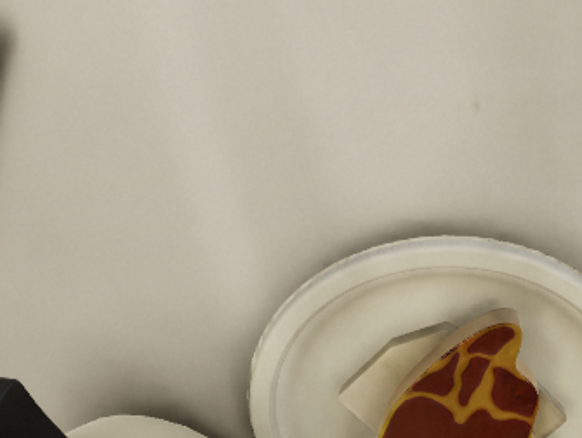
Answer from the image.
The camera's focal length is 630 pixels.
Input: Based on this photo, what's the distance between the beige flat block at pixel (363, 395) and pixel (145, 265)? Reply in plain English.
Output: The distance is about 95 mm.
Input: How far does the beige flat block at pixel (363, 395) lie from the point of view of this shot? Reply in plain English.
Output: I'd say 225 mm.
Input: Estimate the camera's range to pixel (303, 339). Reply in plain English.
Output: I'd estimate 220 mm.
Input: does the camera sit more than 80 mm from pixel (296, 98)
(Y/N)
Output: Y.
Input: Estimate the distance between the camera and pixel (155, 205). Reply in plain English.
Output: Approximately 229 mm.
Input: How far apart are pixel (534, 341) and pixel (158, 70) in real space, point to point? Reply in plain English.
Output: About 161 mm, straight-line.
Input: Give me the range from the camera to pixel (534, 341). Reply in plain English.
Output: The depth is 210 mm.
